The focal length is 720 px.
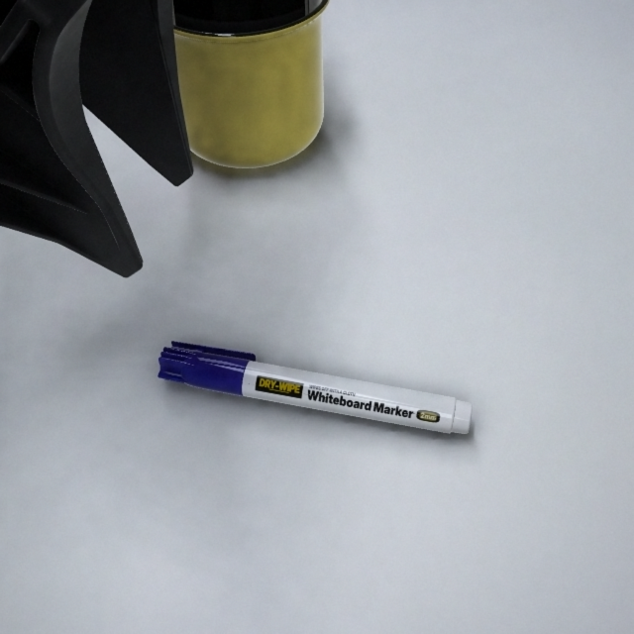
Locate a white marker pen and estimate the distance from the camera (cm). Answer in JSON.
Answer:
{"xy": [317, 386], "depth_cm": 29.4}

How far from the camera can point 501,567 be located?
25.9cm

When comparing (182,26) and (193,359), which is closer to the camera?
(193,359)

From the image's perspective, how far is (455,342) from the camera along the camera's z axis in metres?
0.329

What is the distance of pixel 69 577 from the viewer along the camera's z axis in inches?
10.18

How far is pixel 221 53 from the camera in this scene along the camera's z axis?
13.93 inches

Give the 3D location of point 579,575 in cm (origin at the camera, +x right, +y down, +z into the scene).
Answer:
(9.3, 9.2, 25.7)

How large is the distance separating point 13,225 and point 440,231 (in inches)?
8.46

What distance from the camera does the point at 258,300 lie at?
0.348 metres

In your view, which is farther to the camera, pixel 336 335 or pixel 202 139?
pixel 202 139

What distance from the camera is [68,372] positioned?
32.0cm

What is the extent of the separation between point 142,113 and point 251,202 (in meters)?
0.123

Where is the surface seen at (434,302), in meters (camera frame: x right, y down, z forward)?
(0.056, -0.007, 0.346)

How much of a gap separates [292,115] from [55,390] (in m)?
0.189

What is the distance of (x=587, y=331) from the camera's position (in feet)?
1.091

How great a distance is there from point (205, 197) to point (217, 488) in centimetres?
18.0

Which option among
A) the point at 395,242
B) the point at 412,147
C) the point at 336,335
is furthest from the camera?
the point at 412,147

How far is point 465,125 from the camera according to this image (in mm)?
445
